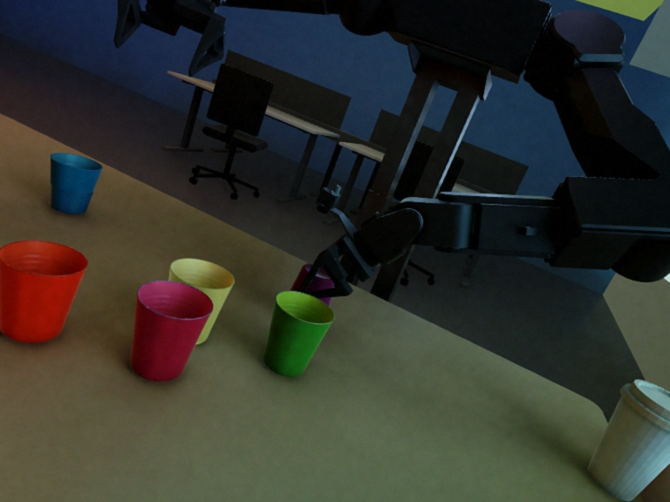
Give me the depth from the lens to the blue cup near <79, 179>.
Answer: approx. 75.0 centimetres
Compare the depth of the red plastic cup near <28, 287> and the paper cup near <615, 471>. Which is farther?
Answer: the paper cup
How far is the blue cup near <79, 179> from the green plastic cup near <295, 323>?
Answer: approx. 46.6 centimetres
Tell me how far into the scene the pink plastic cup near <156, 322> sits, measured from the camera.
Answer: approx. 44.8 centimetres
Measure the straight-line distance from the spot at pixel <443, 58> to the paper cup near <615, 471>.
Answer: approx. 74.9 centimetres
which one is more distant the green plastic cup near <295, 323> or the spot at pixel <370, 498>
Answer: the green plastic cup near <295, 323>
